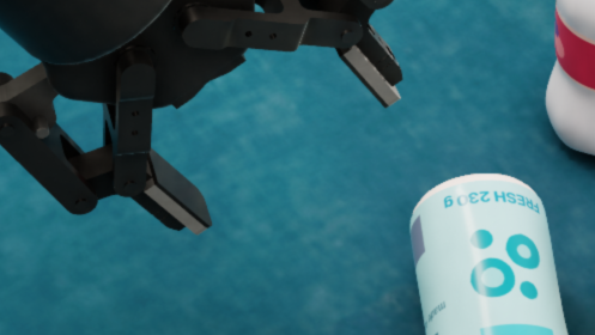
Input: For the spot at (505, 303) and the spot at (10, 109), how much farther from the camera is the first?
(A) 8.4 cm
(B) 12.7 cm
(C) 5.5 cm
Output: (A)
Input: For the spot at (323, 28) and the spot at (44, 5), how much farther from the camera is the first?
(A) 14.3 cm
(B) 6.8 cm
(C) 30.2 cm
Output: (B)
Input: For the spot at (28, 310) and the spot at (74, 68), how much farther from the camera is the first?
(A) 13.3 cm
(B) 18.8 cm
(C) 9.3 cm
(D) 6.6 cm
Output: (B)
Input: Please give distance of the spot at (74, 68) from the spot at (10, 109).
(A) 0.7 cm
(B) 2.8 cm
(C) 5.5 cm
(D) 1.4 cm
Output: (B)
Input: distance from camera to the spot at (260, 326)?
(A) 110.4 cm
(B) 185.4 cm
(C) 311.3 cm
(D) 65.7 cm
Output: (D)
